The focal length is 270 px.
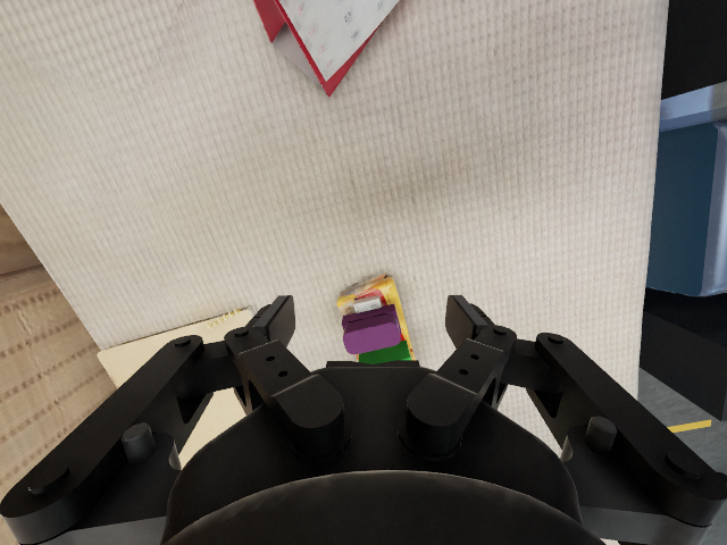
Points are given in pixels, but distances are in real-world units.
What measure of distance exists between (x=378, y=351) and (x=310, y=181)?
21.8 centimetres

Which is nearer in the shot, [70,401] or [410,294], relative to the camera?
[410,294]

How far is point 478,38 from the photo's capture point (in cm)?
25.7

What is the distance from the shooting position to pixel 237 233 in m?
0.322

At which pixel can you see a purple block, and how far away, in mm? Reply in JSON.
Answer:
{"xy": [366, 336], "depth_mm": 280}

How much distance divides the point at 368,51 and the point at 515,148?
0.183 m

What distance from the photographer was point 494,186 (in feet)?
0.982

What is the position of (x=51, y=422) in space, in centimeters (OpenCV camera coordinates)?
(-56.3, 27.4, 51.6)

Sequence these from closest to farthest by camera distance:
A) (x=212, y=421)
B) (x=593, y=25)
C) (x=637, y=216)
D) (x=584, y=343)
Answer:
(x=593, y=25)
(x=637, y=216)
(x=584, y=343)
(x=212, y=421)

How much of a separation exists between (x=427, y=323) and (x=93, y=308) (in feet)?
1.402

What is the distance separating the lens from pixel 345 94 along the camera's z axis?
27.6 cm

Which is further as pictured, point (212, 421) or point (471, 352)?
point (212, 421)

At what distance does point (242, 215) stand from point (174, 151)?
0.091 m

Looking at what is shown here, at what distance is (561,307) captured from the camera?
0.342 m

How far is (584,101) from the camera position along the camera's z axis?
0.880 ft

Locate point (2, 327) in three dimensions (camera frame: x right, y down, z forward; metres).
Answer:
(-0.542, 0.084, 0.432)

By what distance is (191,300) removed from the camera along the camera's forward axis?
35.0 centimetres

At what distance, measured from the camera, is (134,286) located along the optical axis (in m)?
0.344
